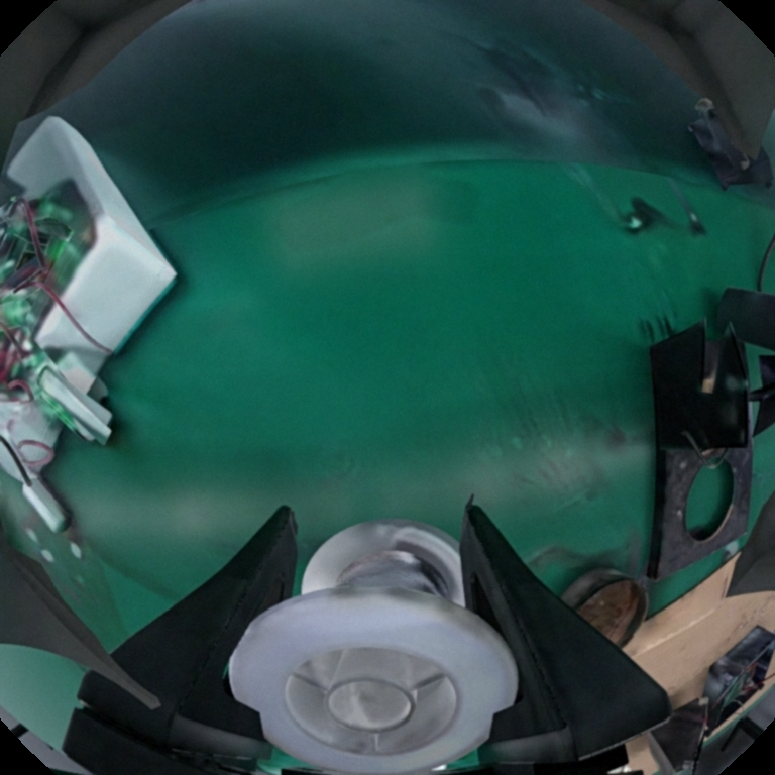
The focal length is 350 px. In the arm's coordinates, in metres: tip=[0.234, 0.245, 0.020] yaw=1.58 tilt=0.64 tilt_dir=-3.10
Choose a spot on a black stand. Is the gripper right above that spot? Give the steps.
Black stand: at (713, 418)
Spot straight below the gripper: (387, 476)
Error right in the picture ≈ 0.167 m
Error up in the picture ≈ 0.029 m
Picture right, in the arm's axes = (cos(yaw), sin(yaw)) = (cos(1.58), sin(1.58)) = (-0.009, 1.000)
Picture up, in the arm's axes = (-sin(yaw), cos(yaw)) = (-1.000, -0.009)
Move = error right * picture right + error up * picture up = 0.167 * (-0.009, 1.000) + 0.029 * (-1.000, -0.009) = (-0.031, 0.167) m
Goal = tip + move = (0.234, 0.245) + (-0.031, 0.167) = (0.203, 0.412) m
Distance to move = sqrt((-0.031)^2 + 0.167^2) = 0.170 m
Lined up (within 0.02 m)? 0.170 >= 0.02, so no
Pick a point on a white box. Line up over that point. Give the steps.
White box: at (103, 254)
Spot straight below the gripper: (387, 476)
Error right in the picture ≈ -0.164 m
Error up in the picture ≈ 0.117 m
Picture right, in the arm's axes = (cos(yaw), sin(yaw)) = (cos(1.58), sin(1.58)) = (-0.009, 1.000)
Picture up, in the arm's axes = (-sin(yaw), cos(yaw)) = (-1.000, -0.009)
Move = error right * picture right + error up * picture up = -0.164 * (-0.009, 1.000) + 0.117 * (-1.000, -0.009) = (-0.116, -0.165) m
Goal = tip + move = (0.234, 0.245) + (-0.116, -0.165) = (0.118, 0.080) m
Distance to move = sqrt((-0.116)^2 + (-0.165)^2) = 0.202 m
Already lined up (within 0.02 m)? 0.202 >= 0.02, so no
